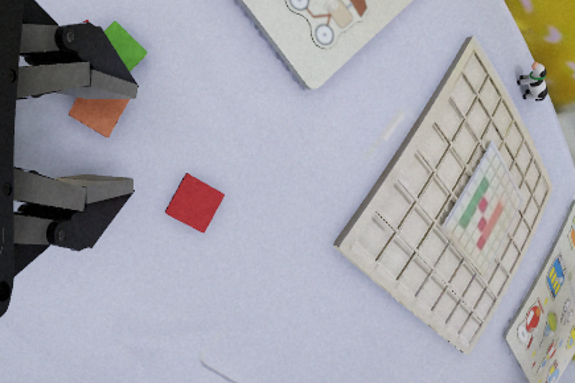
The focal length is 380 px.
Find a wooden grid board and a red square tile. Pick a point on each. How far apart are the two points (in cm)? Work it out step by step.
Wooden grid board: pixel (438, 161), depth ≈ 28.7 cm
Red square tile: pixel (200, 197), depth ≈ 20.9 cm
Difference in the image plane ≈ 16.7 cm
Depth difference = 28.7 - 20.9 = 7.8 cm
Distance = √(difference in the image plane² + depth difference²) = √(16.7² + 7.8²) = 18.4 cm
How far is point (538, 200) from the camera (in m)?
0.364
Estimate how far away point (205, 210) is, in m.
0.210
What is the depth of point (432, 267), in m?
0.282
